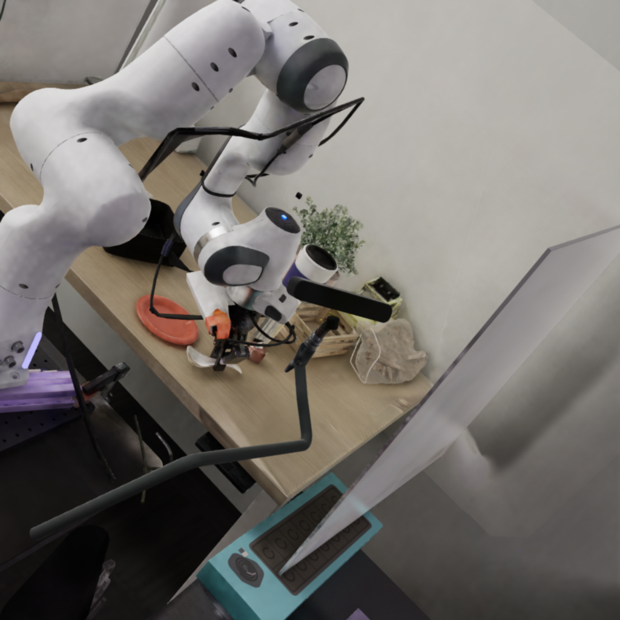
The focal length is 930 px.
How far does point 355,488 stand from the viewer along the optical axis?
5.097ft

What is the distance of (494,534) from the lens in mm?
2289

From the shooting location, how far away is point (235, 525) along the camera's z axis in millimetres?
2105

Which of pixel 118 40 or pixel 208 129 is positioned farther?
pixel 118 40

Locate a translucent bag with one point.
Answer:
(392, 347)

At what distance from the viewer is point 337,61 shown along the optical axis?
48.20 inches

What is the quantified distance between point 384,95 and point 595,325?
724 millimetres

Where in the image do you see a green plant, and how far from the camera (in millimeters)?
(341, 238), 2159 millimeters

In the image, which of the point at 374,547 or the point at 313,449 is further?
the point at 374,547

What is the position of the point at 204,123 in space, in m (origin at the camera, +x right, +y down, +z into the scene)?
(-0.278, -0.493, 2.456)

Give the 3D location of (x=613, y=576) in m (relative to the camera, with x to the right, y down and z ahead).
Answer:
(0.709, 0.621, 2.167)

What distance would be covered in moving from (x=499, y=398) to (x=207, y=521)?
2.904ft

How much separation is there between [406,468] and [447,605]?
682 mm

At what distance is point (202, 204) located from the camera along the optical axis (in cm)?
155.8

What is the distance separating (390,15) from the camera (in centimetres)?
216.2

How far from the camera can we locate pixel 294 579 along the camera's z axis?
65.28 inches

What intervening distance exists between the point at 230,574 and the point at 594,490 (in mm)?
980

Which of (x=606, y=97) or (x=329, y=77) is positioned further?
(x=606, y=97)

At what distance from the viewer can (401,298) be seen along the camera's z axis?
2.29 metres
